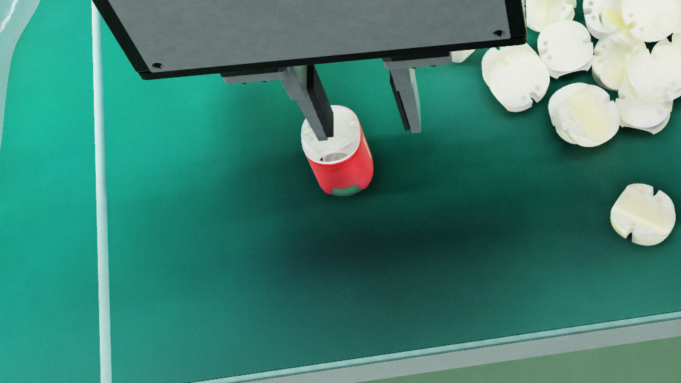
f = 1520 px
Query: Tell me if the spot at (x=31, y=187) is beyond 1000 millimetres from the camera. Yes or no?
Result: no
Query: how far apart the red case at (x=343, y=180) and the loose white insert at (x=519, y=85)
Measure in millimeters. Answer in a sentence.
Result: They're about 94 millimetres apart.
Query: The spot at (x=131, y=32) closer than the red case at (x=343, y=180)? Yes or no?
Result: yes
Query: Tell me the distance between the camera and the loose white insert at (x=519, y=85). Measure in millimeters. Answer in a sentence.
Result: The loose white insert at (x=519, y=85) sits about 709 millimetres away.
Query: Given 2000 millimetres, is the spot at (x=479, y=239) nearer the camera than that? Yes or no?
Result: yes
